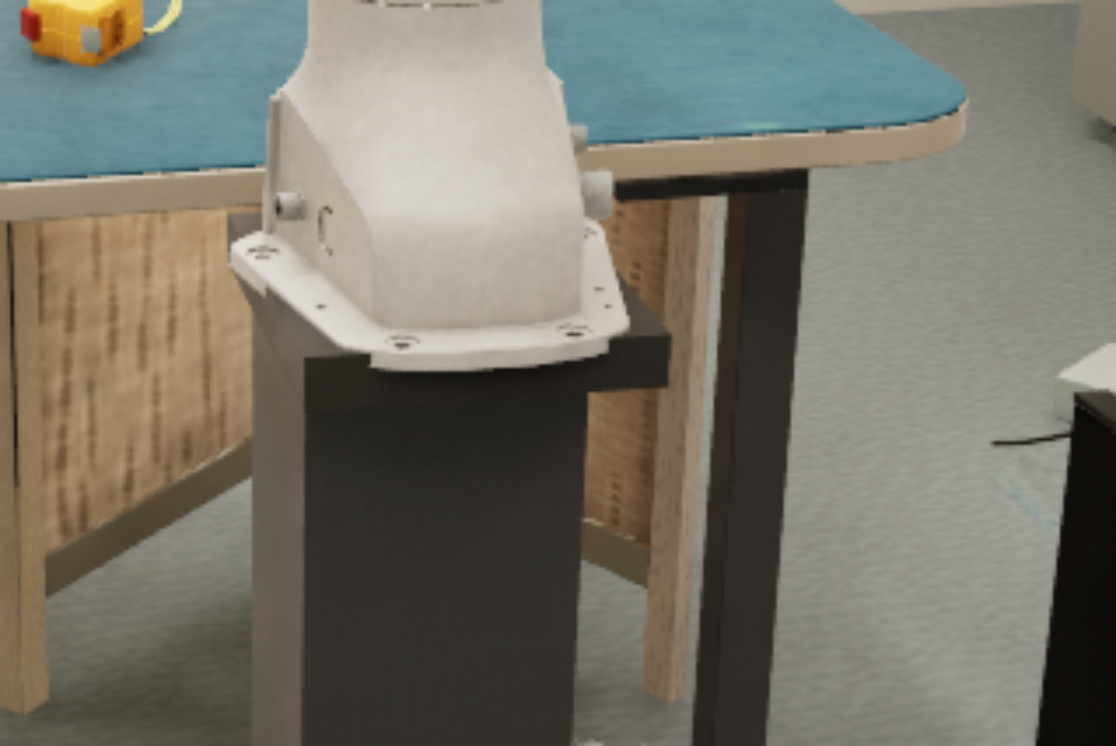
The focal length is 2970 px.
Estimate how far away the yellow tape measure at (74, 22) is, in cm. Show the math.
Physical size: about 7.9 cm
Endpoints: (21, 22), (142, 22)
Size in the image = 142 - 21 = 121 px
Depth = focal length * physical size / size in the image = 2970 * 7.9 / 121 = 193.9 cm
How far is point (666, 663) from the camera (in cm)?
257.5
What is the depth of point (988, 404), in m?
3.23
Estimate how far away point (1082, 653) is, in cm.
232.1
